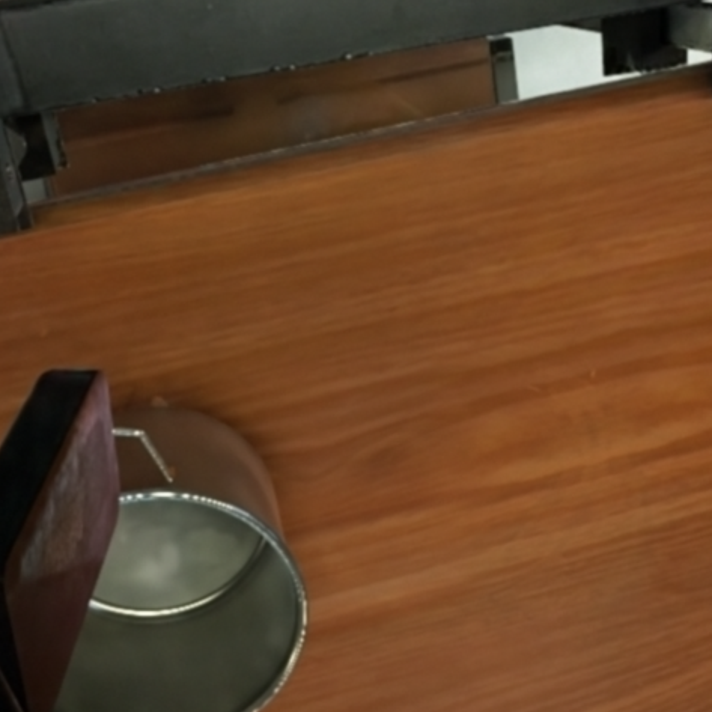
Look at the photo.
Operator: Find the distance between the surface at x=366, y=682 and the camera. Roughly is fine.
Robot: 0.43 m
Operator: Find the distance between the surface at x=15, y=541 and the camera. Roughly is fine.
Robot: 0.09 m
Operator: Find the distance between the surface at x=328, y=2 and the camera. Roughly is fine.
Robot: 0.34 m
Operator: Find the distance between the surface at x=249, y=407 and the camera. Roughly is fine.
Robot: 0.37 m
